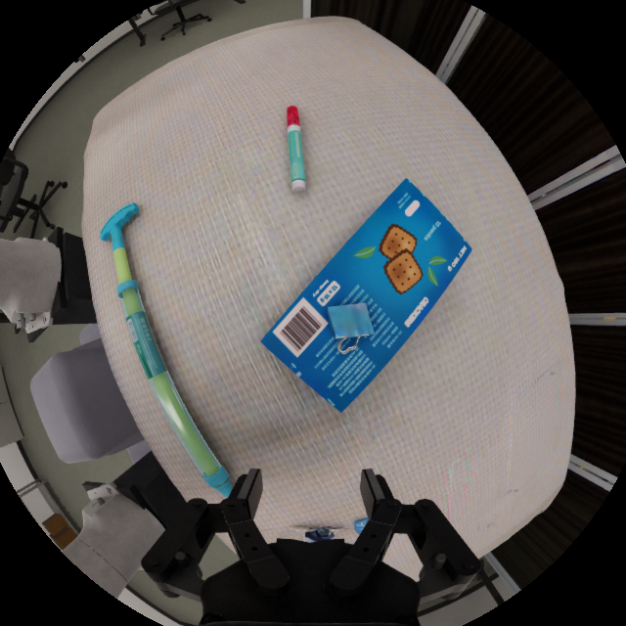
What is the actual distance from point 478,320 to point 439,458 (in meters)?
0.19

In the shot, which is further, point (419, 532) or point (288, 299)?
point (288, 299)

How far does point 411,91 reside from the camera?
25.9cm

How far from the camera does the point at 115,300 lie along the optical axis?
25.7 centimetres

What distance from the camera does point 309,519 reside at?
0.25 meters

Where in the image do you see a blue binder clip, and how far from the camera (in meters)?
[346,328], 0.192 meters

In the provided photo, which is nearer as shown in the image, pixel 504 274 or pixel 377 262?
pixel 377 262

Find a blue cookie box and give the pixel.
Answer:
[374,265]

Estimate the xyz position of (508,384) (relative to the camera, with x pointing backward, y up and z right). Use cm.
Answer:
(-25.2, -10.3, 28.1)

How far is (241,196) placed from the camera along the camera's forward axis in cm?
25.7

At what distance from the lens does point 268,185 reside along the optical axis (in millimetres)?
257

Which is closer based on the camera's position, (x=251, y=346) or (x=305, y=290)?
(x=305, y=290)

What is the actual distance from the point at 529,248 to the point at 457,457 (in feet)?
1.09

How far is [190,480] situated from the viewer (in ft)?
0.83

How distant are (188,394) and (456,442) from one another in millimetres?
357

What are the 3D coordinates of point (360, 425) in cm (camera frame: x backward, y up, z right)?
(-25.3, -13.1, 5.5)

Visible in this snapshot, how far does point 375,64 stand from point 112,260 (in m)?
0.56

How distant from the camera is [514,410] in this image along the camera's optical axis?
0.25 m

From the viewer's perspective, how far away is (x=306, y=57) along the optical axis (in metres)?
0.26
